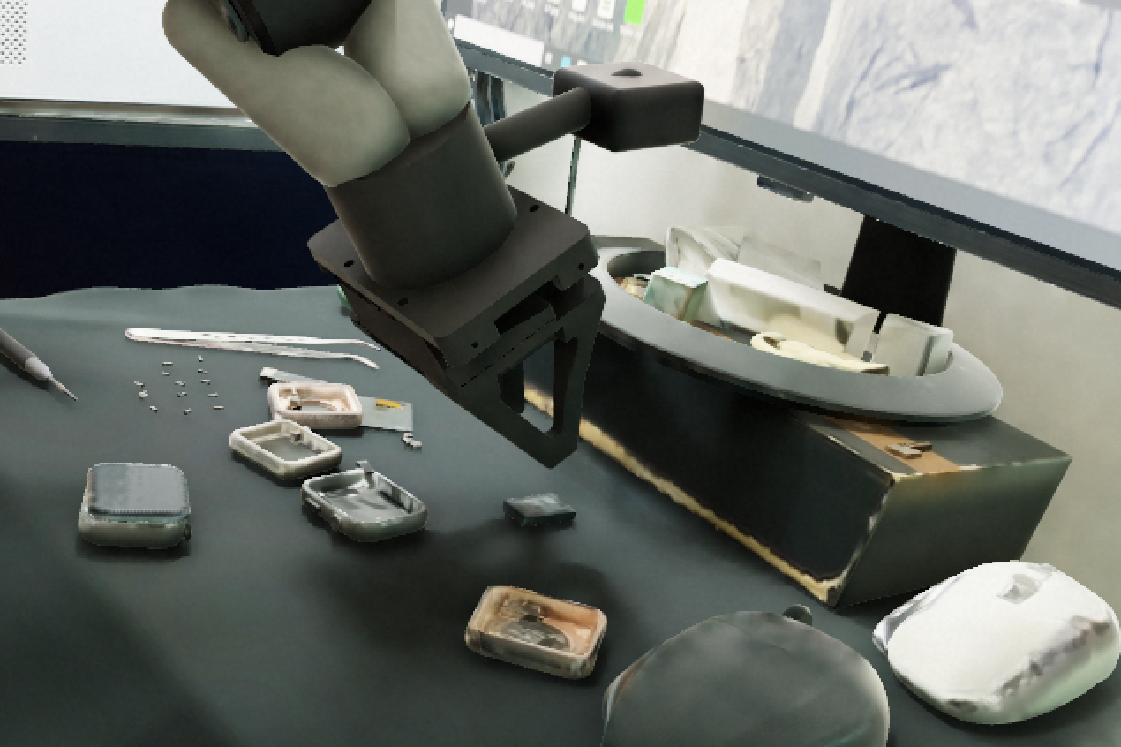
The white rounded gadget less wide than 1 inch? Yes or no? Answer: no
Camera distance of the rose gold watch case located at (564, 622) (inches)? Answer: Depth: 19.1 inches.
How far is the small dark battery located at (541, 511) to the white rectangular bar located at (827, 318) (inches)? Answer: Close to 6.7 inches.
